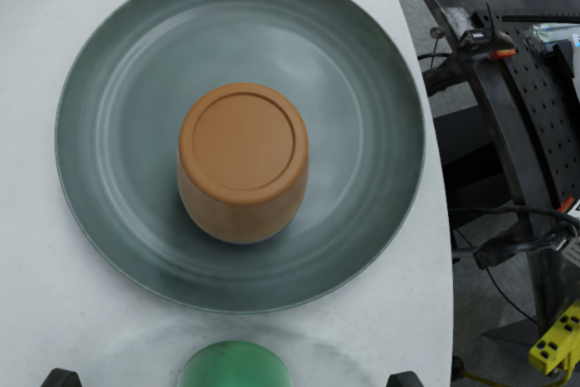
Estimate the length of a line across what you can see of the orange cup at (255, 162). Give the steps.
Physical size ≈ 5.1 cm
Edges: (176, 162), (308, 162)
Size in the image = 308 - 176 = 132 px
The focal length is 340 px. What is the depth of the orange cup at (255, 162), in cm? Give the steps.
Depth = focal length · physical size / size in the image = 340 · 5.1 / 132 = 13.1 cm
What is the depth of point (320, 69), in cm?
24.8
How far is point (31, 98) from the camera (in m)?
0.25
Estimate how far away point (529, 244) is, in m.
0.24
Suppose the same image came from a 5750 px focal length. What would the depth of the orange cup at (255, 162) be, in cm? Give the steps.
Depth = focal length · physical size / size in the image = 5750 · 5.1 / 132 = 222.2 cm
